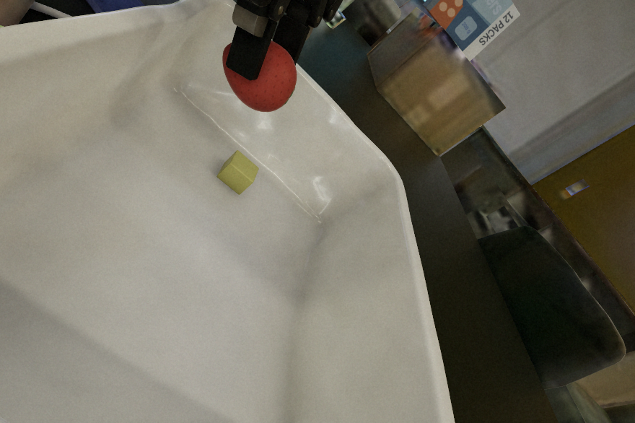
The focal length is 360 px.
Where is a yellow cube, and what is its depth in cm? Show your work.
Position in the image: (244, 169)
Endpoints: (227, 185), (249, 159)
Span in pixels = √((249 − 227)² + (185 − 159)²) = 34 px
True span ≈ 3.3 cm
Depth = focal length × true span ÷ span in pixels = 360 × 3.3 ÷ 34 = 34.9 cm
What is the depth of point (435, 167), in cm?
126.1
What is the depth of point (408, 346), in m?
0.219
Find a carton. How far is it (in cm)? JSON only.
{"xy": [409, 82], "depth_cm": 131.1}
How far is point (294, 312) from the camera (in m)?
0.299
